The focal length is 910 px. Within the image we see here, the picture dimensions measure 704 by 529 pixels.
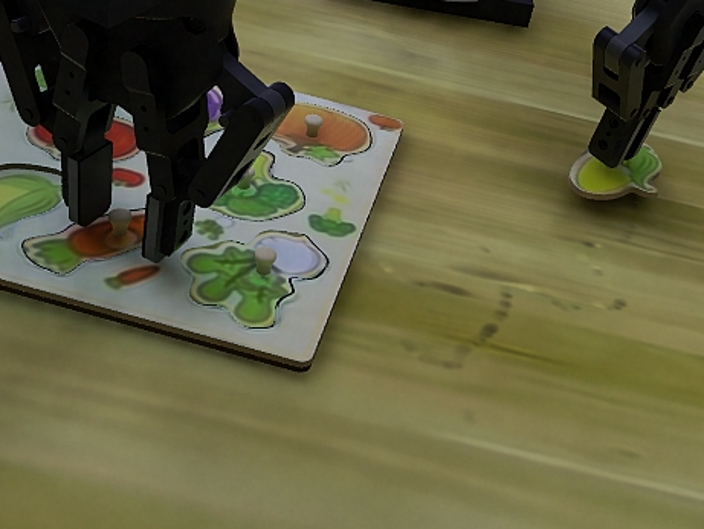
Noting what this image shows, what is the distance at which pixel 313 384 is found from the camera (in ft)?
1.270

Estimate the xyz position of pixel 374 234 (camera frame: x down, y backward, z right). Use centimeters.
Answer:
(-1.6, -47.6, 1.2)

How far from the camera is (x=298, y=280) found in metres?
0.426

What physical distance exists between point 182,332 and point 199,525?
0.304ft

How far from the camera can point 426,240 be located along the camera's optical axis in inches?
18.85

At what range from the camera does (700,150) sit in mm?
608

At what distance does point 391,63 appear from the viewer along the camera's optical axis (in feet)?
2.085

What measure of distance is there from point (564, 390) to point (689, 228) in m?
0.179

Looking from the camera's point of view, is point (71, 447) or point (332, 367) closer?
point (71, 447)

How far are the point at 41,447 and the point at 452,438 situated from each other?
0.523 feet

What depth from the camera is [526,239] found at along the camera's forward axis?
19.44 inches

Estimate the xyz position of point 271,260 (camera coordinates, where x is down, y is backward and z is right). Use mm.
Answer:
(-2, -419, -37)

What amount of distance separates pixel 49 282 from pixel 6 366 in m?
0.045

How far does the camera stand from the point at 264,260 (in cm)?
41.8

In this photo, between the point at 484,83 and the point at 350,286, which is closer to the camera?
the point at 350,286

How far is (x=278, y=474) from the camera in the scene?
34.8cm

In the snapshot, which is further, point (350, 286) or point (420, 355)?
point (350, 286)

